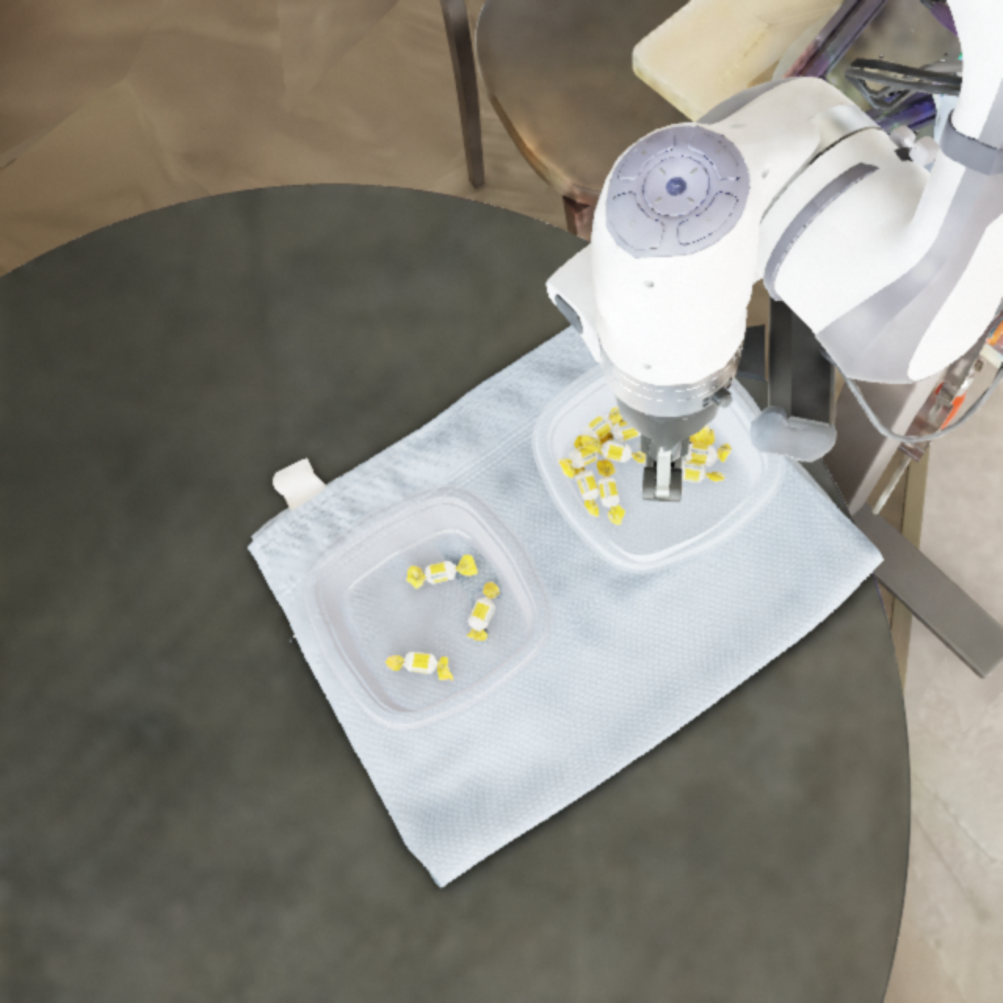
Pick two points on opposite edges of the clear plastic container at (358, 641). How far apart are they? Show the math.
Real span ≈ 17.9 cm
Edges: (329, 672), (523, 543)
Span in the image = √((523 − 329)² + (672 − 543)²) = 233 px
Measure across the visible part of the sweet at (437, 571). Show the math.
Real span ≈ 5.7 cm
Edges: (407, 578), (474, 564)
Span in the image = √((474 − 407)² + (578 − 564)²) = 68 px
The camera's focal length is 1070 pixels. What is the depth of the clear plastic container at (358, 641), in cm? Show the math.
Distance from the camera = focal length × real span / span in the image = 1070 × 17.9 / 233 = 82.2 cm
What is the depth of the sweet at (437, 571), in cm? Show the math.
Distance from the camera = focal length × real span / span in the image = 1070 × 5.7 / 68 = 89.7 cm
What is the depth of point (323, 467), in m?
0.95
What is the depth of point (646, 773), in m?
0.83
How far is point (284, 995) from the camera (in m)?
0.81
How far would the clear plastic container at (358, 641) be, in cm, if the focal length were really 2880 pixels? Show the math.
Distance from the camera = focal length × real span / span in the image = 2880 × 17.9 / 233 = 221.3 cm
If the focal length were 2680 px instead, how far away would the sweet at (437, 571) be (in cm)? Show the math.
Distance from the camera = focal length × real span / span in the image = 2680 × 5.7 / 68 = 224.6 cm
